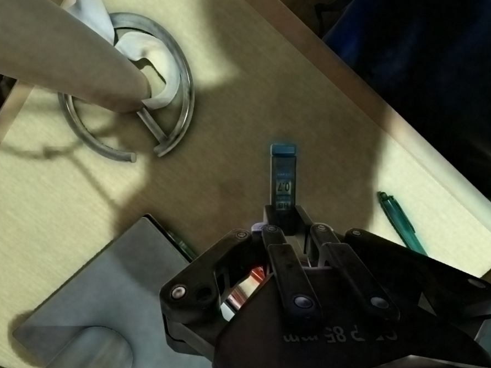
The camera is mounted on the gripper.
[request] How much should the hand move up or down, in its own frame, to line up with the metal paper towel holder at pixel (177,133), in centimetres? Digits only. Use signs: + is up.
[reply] +6.2
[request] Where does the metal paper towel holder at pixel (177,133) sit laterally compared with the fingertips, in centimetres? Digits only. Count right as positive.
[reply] -9.7
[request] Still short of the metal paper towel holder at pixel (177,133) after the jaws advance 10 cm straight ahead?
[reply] no
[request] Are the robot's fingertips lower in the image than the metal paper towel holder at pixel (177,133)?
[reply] yes
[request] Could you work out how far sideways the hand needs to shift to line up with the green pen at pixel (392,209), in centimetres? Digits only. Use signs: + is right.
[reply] +11.4
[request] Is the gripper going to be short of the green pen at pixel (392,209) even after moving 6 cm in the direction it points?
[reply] no
